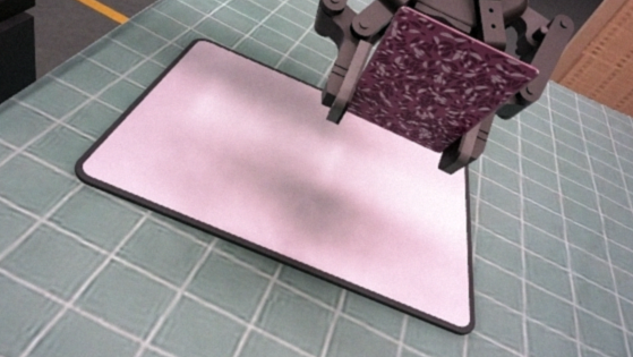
Between the playing card at pixel (446, 82) and the white board at pixel (362, 228), how much farther out is the latter? Answer in a sentence.
Behind the playing card at pixel (446, 82), at a greater camera distance, sits the white board at pixel (362, 228), by 182 millimetres.
Measure the white board at pixel (362, 228) to the playing card at pixel (446, 82), straight line. Answer in a sentence.
The estimated distance from the playing card at pixel (446, 82) to the white board at pixel (362, 228) is 199 millimetres.
What's the camera's distance to the spot at (273, 44)? Answer in a sentence.
The scene depth at the spot at (273, 44) is 546 millimetres.
how far away is the spot at (14, 15) from the camera in this shot
Answer in a sentence.
Along the camera's viewing axis, the spot at (14, 15) is 430 millimetres out.
